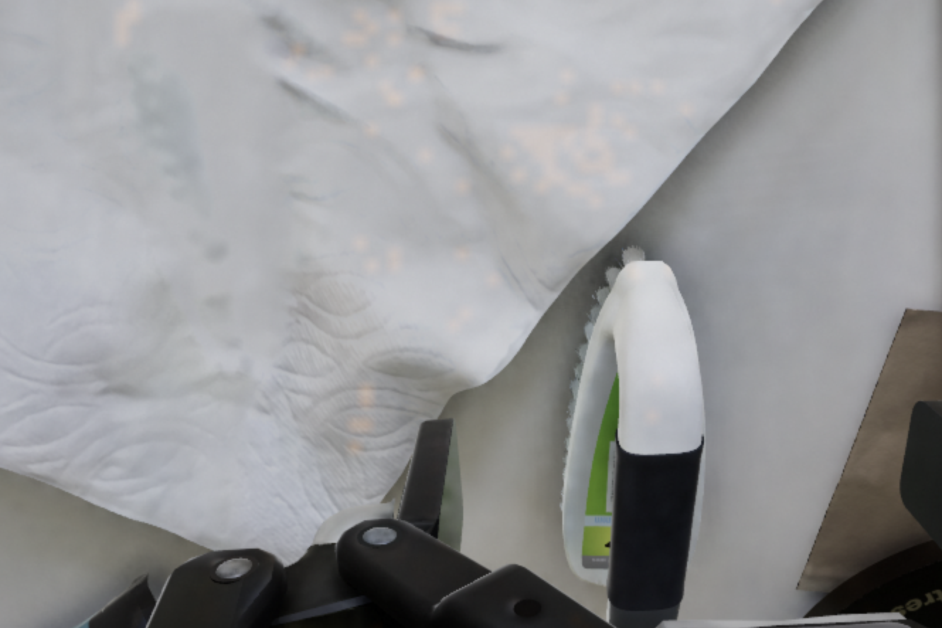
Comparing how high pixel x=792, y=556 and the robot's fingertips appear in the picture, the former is lower.
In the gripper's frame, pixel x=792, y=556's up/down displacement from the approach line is 3.6 inches down.
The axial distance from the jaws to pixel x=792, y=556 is 3.5 inches.
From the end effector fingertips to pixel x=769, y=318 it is 3.5 inches.
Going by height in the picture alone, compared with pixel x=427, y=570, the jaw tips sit higher.
